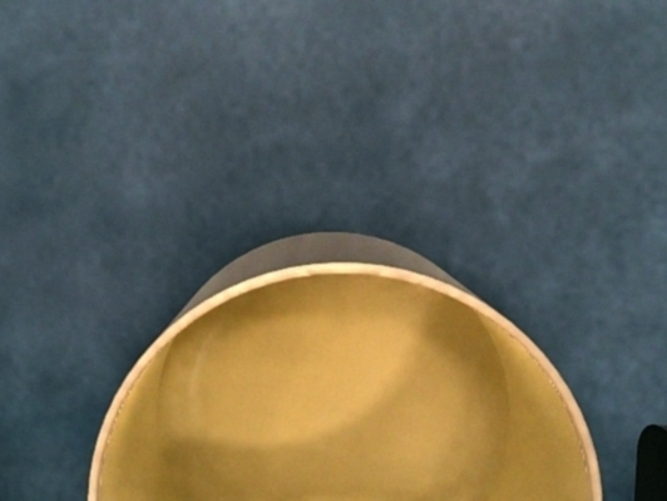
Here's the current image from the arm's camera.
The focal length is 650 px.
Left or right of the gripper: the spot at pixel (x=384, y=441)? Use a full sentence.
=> The lateral correction needed for the spot at pixel (x=384, y=441) is to the right.
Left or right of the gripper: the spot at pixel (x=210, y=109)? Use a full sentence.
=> The lateral correction needed for the spot at pixel (x=210, y=109) is to the left.
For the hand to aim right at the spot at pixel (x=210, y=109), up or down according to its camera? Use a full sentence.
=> The gripper, to aim squarely at the spot at pixel (x=210, y=109), must move in the image up.
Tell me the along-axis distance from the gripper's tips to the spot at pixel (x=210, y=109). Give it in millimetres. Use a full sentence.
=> Moving straight along its axis, the tool tip reaches the level of the spot at pixel (x=210, y=109) after 21 millimetres.
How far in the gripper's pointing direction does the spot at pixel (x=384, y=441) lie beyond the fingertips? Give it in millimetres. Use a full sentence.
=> To be level with the spot at pixel (x=384, y=441), the gripper must still advance 16 millimetres.
